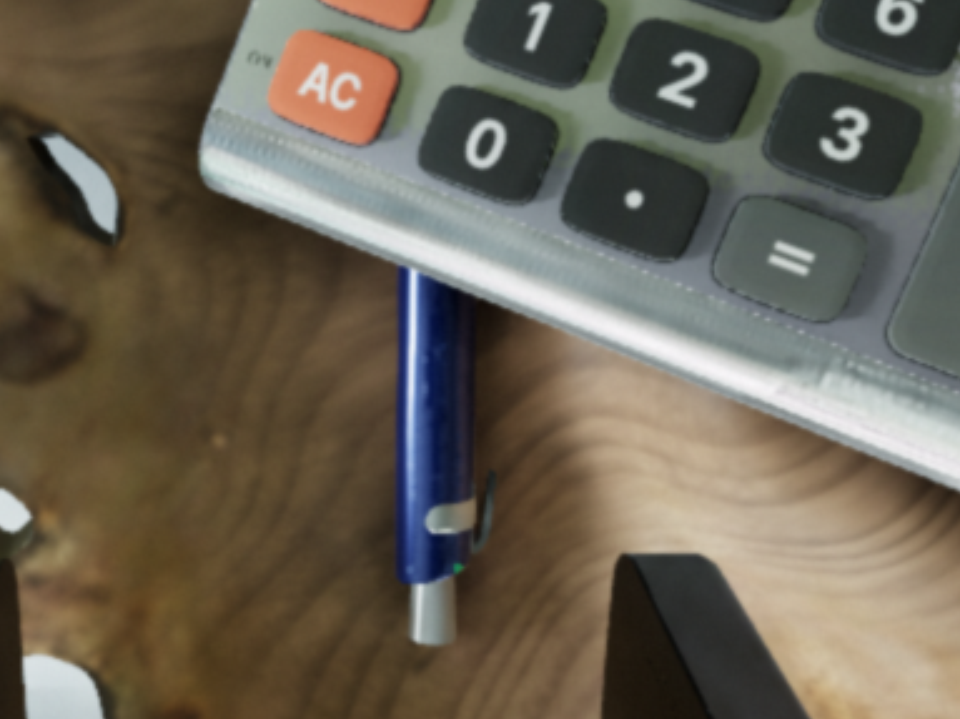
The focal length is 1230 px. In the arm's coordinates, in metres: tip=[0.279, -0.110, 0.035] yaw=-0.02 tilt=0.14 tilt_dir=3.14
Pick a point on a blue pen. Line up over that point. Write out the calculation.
Blue pen: at (429, 399)
Going straight down, the gripper lands at: (390, 313)
Error right in the image ~ 0.006 m
Error up in the image ~ -0.010 m
Image right, in the arm's axes = (cos(yaw), sin(yaw)) = (cos(-0.02), sin(-0.02)) = (1.000, -0.020)
Image up, in the arm's axes = (-sin(yaw), cos(yaw)) = (0.020, 1.000)
Move = error right * image right + error up * image up = 0.006 * (1.000, -0.020) + (-0.010) * (0.020, 1.000) = (0.006, -0.010) m
Goal = tip + move = (0.279, -0.110) + (0.006, -0.010) = (0.285, -0.120) m
Length of the move = sqrt(0.006**2 + (-0.010)**2) = 0.012 m
Already lined up (within 0.02 m)? 0.012 < 0.02, so yes
